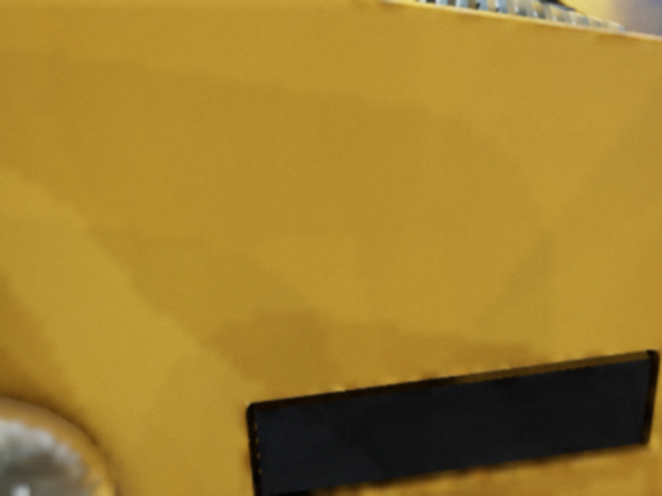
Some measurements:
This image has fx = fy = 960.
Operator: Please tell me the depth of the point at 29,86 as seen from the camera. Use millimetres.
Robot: 27
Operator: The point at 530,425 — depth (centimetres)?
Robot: 3.5
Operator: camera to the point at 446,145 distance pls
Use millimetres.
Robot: 30
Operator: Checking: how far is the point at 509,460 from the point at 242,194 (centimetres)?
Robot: 1.5
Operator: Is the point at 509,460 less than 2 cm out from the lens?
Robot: no
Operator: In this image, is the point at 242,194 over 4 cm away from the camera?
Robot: no
